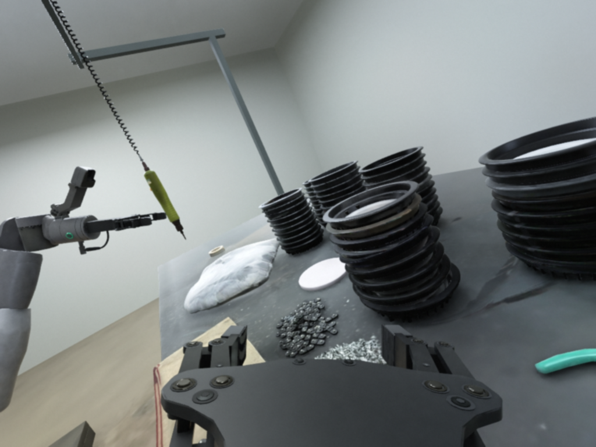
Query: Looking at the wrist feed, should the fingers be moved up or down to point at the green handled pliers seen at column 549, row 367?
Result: To line up on the green handled pliers seen at column 549, row 367, the camera view shows the gripper should go down.
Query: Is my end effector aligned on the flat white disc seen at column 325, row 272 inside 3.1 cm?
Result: No
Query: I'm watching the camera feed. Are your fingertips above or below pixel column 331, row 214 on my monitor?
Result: In the photo, the fingertips are below pixel column 331, row 214.
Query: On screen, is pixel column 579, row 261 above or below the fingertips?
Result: In the picture, pixel column 579, row 261 is above the fingertips.
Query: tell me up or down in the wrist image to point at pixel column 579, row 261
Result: In the gripper's camera frame, the direction toward pixel column 579, row 261 is up.
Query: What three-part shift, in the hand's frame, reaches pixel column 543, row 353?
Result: The end effector reaches pixel column 543, row 353 with its fingertips after moving 21.7 cm to the right, 4.9 cm down and 10.2 cm forward.
